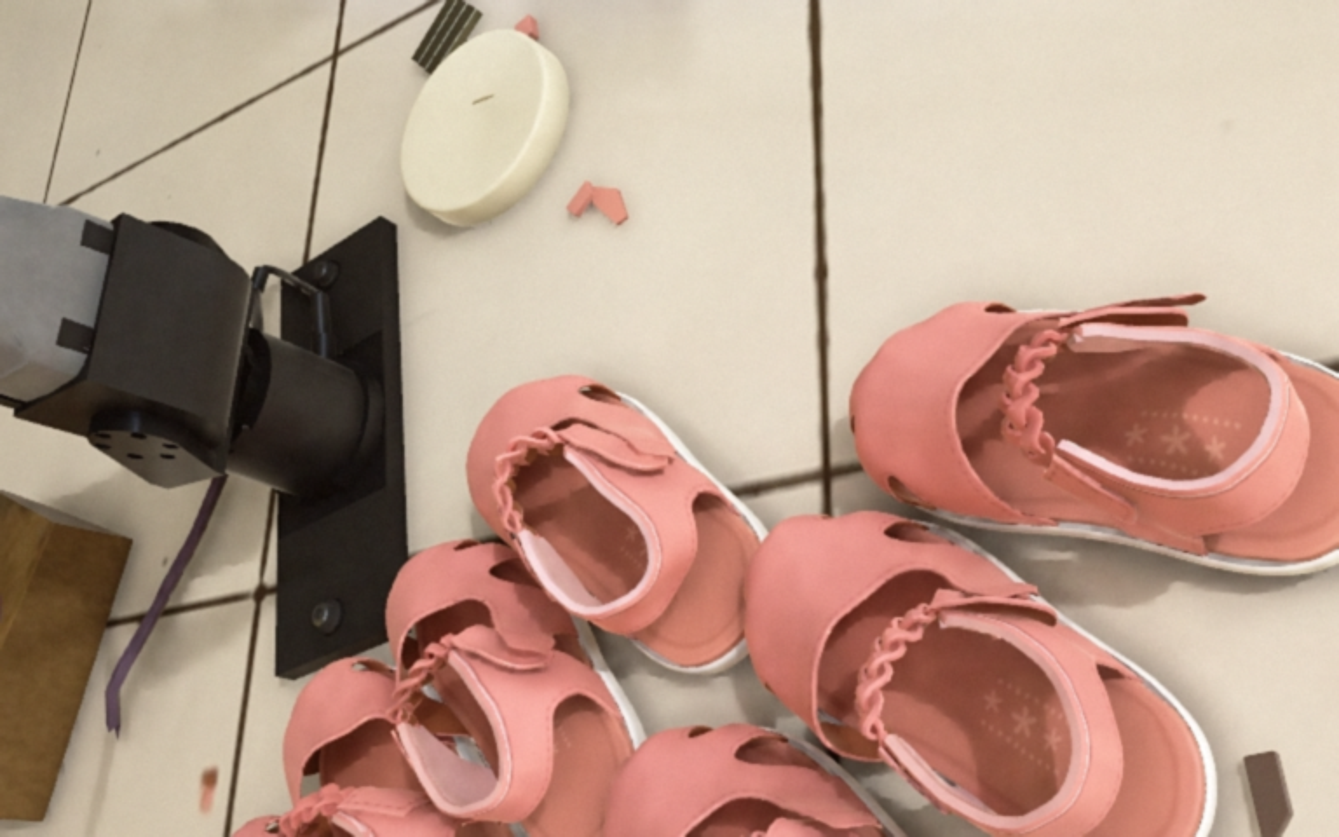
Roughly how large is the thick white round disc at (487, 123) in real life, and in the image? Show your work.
Real span ≈ 9.0 cm
Opposite edges: (433, 214), (536, 41)
Span in pixels = sqrt((536 - 433)^2 + (214 - 41)^2) = 201 px
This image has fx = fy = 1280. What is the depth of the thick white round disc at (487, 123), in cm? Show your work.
Distance from the camera = focal length * real span / span in pixels = 1280 * 9.0 / 201 = 57.3 cm
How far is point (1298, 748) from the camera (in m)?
0.322
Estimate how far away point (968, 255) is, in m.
0.425
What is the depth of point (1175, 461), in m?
0.346
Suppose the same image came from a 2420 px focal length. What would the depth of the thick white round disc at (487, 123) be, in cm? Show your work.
Distance from the camera = focal length * real span / span in pixels = 2420 * 9.0 / 201 = 108.4 cm
